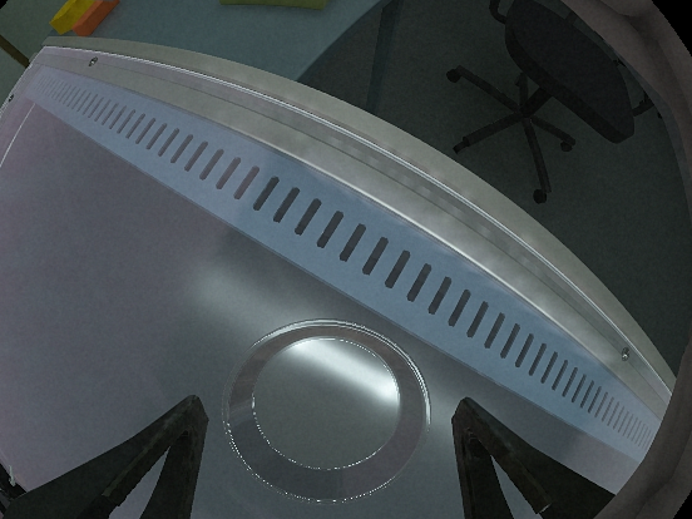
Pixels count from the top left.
**Question:** Guess how far the round shallow dish at pixel (x=292, y=426) is from the lens. (in inches)
**Answer:** 4.0 inches, roughly.

**Question:** In terms of distance to the camera, which is greater: the point at (x=245, y=18) or the point at (x=530, y=143)?
**Answer:** The point at (x=530, y=143) is the more distant one.

**Question:** Would you say the point at (x=296, y=5) sits under 4.4 inches away from the camera? True or false?
**Answer:** False

